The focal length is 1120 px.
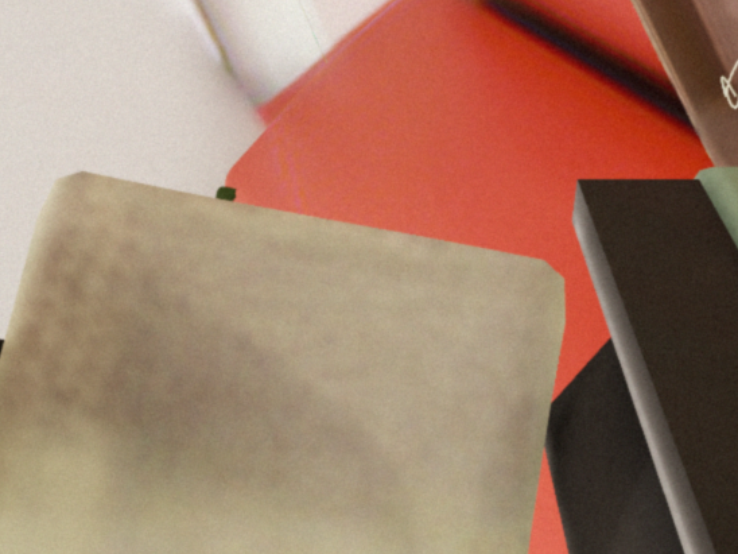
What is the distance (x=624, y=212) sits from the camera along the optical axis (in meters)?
0.066

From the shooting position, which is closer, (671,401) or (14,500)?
(671,401)

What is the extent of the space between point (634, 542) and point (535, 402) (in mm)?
14

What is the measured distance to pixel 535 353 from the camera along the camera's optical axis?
7.6 centimetres

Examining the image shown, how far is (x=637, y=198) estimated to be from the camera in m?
0.068

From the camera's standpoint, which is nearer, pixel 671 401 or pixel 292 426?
pixel 671 401

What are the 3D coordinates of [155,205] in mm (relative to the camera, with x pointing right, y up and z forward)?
(-15, 5, 76)

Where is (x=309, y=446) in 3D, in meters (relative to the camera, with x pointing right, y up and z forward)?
(-0.004, -0.011, 0.074)

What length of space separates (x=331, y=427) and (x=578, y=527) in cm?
1.7

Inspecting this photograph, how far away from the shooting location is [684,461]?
0.159 ft

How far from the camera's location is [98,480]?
0.073m

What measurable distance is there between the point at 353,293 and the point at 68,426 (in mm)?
21

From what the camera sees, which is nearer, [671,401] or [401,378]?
[671,401]

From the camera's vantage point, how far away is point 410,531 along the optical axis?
0.074m

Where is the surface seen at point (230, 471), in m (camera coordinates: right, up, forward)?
(-0.009, -0.013, 0.073)

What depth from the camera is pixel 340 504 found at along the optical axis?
2.89 inches

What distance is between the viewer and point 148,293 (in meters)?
0.075

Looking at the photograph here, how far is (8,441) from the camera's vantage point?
0.074 meters
